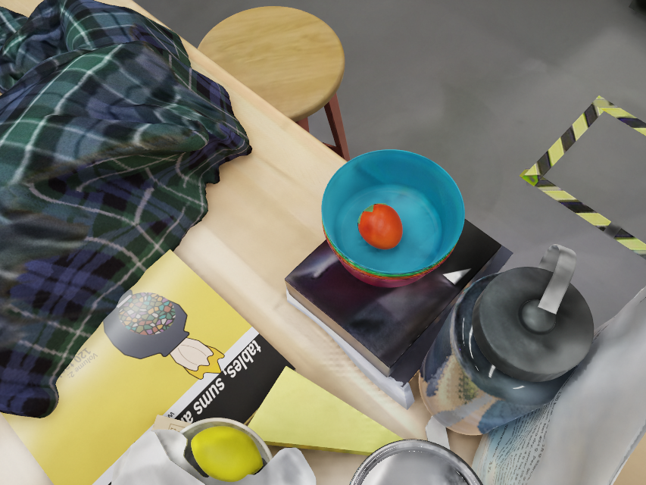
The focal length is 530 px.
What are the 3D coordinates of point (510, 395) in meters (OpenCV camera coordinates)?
(0.119, 0.097, 0.340)

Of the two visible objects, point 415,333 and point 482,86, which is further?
point 482,86

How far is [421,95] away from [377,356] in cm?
166.4

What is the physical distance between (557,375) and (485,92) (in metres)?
1.82

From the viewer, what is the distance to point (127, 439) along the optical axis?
1.604ft

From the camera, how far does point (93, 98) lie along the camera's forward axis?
1.679 feet

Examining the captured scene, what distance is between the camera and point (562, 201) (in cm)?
176.8

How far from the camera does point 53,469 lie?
477 millimetres

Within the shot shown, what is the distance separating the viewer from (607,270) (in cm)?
166.4

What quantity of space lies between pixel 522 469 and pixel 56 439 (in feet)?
1.34

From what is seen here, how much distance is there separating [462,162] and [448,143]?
0.291 feet

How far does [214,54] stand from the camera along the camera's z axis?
1154mm

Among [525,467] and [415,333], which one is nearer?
[525,467]

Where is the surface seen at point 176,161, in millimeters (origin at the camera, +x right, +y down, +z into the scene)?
(-157, -86, 559)

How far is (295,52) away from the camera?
3.788 feet

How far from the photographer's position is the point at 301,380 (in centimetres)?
48.4

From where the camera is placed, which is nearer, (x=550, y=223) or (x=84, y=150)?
(x=84, y=150)
